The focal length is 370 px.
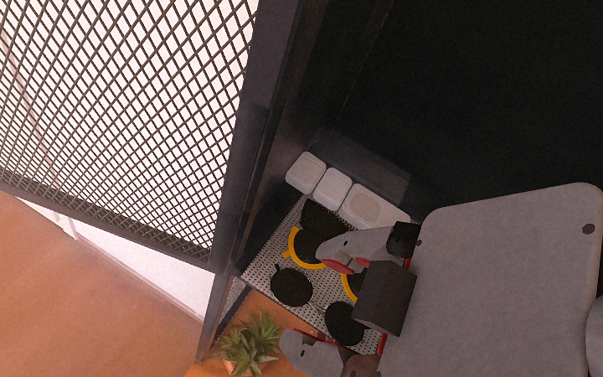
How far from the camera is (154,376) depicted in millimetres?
1439

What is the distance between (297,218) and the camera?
0.501m

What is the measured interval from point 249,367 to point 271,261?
357 millimetres

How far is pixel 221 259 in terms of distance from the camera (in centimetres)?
38.7

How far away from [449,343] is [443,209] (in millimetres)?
92

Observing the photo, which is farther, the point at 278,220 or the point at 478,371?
the point at 278,220

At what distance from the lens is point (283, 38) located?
0.626 feet

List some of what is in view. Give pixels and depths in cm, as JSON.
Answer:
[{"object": "round dark sunglasses", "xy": [296, 294], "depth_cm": 41.4}, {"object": "potted green succulent", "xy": [245, 353], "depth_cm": 69.6}, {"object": "mesh cabinet door", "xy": [262, 67], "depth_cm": 20.7}, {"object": "white earbud case", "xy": [302, 168], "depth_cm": 53.4}]

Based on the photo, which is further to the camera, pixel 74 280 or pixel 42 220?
pixel 42 220

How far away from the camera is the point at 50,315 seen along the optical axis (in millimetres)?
1463

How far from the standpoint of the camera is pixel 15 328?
55.24 inches

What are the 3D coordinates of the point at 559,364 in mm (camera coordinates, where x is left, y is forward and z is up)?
(-101, 145, -69)

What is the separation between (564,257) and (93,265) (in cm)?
181.5

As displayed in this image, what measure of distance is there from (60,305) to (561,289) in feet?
5.829

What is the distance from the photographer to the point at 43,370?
1.351m

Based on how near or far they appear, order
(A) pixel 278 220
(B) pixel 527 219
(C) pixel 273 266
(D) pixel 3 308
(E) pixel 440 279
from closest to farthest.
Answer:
(B) pixel 527 219
(E) pixel 440 279
(C) pixel 273 266
(A) pixel 278 220
(D) pixel 3 308

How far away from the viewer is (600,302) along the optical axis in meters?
0.145

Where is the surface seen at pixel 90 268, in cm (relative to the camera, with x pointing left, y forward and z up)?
(92.7, 161.1, -35.1)
